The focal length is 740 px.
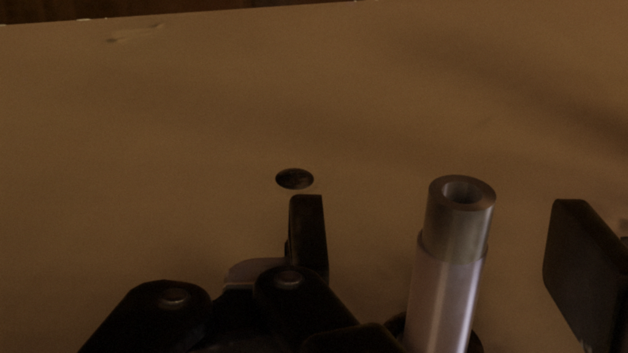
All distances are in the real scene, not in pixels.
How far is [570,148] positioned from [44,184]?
0.189m

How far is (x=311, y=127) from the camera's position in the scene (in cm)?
28.5

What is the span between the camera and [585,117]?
301 millimetres

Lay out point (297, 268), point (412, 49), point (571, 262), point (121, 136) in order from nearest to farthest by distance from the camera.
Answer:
point (297, 268)
point (571, 262)
point (121, 136)
point (412, 49)

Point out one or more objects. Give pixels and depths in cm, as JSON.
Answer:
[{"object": "foosball stick", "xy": [462, 221], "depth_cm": 15.4}]

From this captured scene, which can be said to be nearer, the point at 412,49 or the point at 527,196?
the point at 527,196

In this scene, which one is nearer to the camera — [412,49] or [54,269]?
[54,269]

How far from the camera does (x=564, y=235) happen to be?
16.1 cm

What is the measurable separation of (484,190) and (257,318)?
63mm

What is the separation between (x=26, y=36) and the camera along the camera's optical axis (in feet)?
1.151

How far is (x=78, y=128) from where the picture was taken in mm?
277

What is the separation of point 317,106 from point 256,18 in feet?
0.339

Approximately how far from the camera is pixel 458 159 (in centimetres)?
26.8

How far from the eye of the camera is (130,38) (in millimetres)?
354

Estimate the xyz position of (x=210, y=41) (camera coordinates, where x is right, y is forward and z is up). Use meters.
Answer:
(-0.049, 0.354, 0.064)

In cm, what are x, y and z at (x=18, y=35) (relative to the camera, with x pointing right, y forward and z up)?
(-14.0, 35.2, 6.7)

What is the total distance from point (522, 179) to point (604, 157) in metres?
0.039

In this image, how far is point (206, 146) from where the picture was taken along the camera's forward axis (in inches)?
10.59
